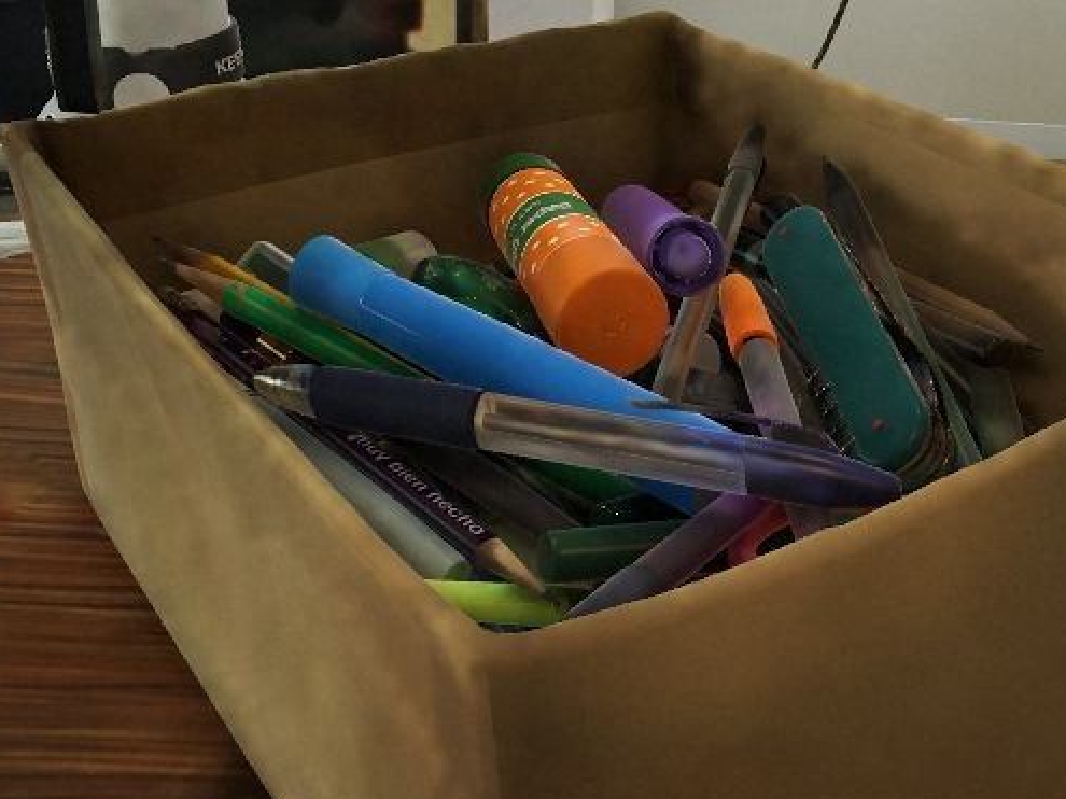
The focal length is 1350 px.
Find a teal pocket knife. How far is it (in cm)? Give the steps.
Position in the image: (892, 384)
Opposite edges: (814, 370), (904, 325)
Size in pixels = √((904 − 814)² + (370 − 325)²) = 101 px
Real size ≈ 2.3 cm
Distance = focal length × real size / size in pixels = 1350 × 2.3 / 101 = 30.7 cm
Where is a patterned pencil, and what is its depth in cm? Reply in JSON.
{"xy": [455, 524], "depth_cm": 26.8}
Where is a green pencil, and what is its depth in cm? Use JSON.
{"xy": [334, 349], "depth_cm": 30.7}
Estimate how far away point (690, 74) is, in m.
0.41
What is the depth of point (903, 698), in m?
0.21
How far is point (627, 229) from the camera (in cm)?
35.5
